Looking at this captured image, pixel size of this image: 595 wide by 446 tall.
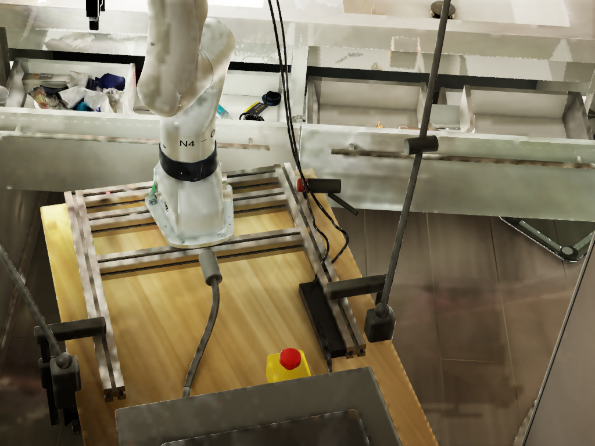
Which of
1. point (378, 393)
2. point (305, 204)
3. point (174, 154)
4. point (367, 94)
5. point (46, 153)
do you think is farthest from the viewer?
point (367, 94)

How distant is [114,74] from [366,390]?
1234 mm

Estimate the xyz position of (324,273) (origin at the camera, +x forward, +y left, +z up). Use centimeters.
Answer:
(223.8, -5.4, -10.1)

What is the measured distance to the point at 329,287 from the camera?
85.43 inches

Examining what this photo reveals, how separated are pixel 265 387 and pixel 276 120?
1004mm

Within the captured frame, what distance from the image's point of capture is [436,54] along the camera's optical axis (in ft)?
7.10

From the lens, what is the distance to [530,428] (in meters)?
2.15

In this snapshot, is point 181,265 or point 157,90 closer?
point 157,90

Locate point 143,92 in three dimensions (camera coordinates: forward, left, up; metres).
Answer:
(2.032, 0.280, 0.238)

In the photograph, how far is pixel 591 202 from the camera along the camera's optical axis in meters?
2.63

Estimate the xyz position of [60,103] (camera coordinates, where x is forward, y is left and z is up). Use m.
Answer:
(2.737, 0.581, 0.294)

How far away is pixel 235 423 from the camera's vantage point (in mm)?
1891

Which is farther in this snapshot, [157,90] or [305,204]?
[305,204]

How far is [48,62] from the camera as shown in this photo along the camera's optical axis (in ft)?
9.19

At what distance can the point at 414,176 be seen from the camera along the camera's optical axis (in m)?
2.14

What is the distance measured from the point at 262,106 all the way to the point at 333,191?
0.50 metres

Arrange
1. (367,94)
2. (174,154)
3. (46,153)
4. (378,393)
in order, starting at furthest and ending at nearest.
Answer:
(367,94) → (46,153) → (174,154) → (378,393)

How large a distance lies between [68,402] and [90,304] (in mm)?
196

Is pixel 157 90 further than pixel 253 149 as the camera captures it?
No

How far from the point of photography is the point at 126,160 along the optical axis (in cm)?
256.5

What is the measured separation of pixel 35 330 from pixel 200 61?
1.901 feet

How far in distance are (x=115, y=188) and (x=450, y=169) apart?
2.501ft

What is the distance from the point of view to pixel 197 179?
2222mm
